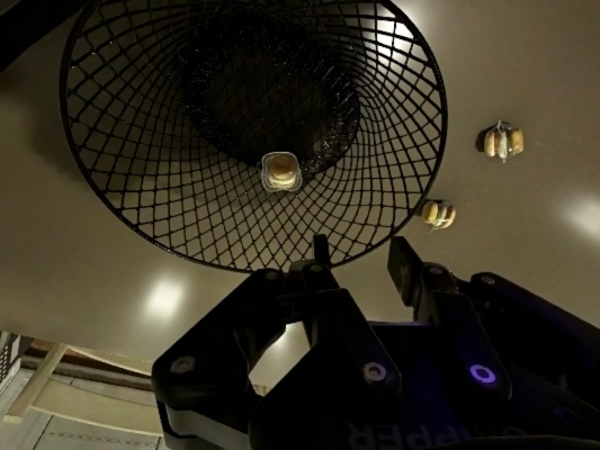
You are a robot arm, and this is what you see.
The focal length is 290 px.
Of the packaged hamburger located at (447, 212) and the black mesh basket located at (430, 63), which is a longer way from the camera?
[A] the black mesh basket [B] the packaged hamburger
Answer: [B] the packaged hamburger
How far does the surface at (17, 147) lie from the point of view of this shot?
[A] 26cm [B] 41cm
Answer: [A] 26cm
Let me check the distance from the packaged hamburger located at (447, 212) to the hamburger toy located at (274, 171).
[A] 9cm [B] 4cm [C] 37cm [D] 18cm
Answer: [D] 18cm
Out of the surface at (97, 261) and the hamburger toy located at (274, 171), which one is the farther away?
[A] the hamburger toy located at (274, 171) [B] the surface at (97, 261)
Answer: [B] the surface at (97, 261)
Could you check if the surface at (360, 117) is closer to the camera than 20cm?
[A] No [B] Yes
Answer: [A] No
distance from camera to the surface at (330, 318)?
[A] 4cm [B] 18cm [C] 38cm [D] 9cm
Answer: [D] 9cm
